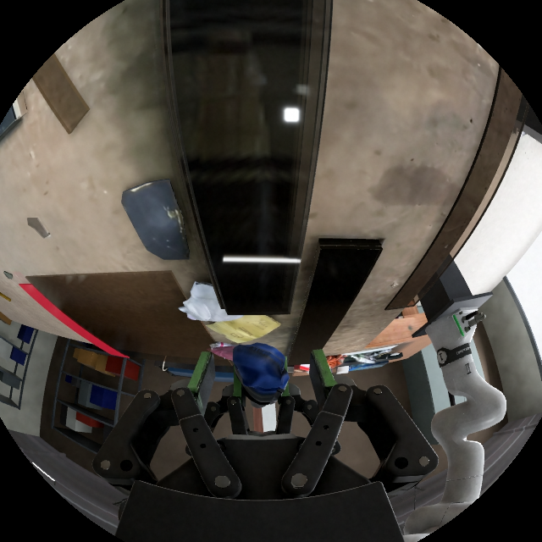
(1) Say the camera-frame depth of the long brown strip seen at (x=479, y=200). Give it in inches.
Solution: 7.5 in.
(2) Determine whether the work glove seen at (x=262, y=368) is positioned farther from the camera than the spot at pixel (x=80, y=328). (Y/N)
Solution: N.
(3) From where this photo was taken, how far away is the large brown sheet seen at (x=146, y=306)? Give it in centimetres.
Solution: 38.3 cm.
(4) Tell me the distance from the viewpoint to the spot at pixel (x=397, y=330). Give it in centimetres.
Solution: 111.2 cm.
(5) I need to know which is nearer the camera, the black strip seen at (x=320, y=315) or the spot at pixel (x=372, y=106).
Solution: The spot at pixel (x=372, y=106).
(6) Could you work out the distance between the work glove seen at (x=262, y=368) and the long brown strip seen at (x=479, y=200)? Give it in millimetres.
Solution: 358 mm.
